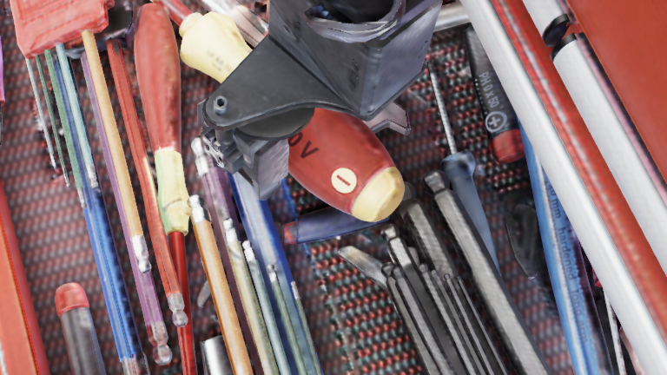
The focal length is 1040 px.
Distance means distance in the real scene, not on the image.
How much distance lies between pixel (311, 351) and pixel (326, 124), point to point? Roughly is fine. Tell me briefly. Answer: 8 cm or so.
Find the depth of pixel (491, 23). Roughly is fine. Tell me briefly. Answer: Depth: 33 cm.
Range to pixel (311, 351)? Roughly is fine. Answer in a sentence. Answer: Its depth is about 36 cm.
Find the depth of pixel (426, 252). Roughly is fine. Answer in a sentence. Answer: It's 38 cm away.
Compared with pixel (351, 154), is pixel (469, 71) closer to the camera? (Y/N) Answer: N.
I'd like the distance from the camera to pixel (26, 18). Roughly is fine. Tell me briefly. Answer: Around 40 cm.
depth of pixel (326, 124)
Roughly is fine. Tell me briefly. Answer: 37 cm from the camera.
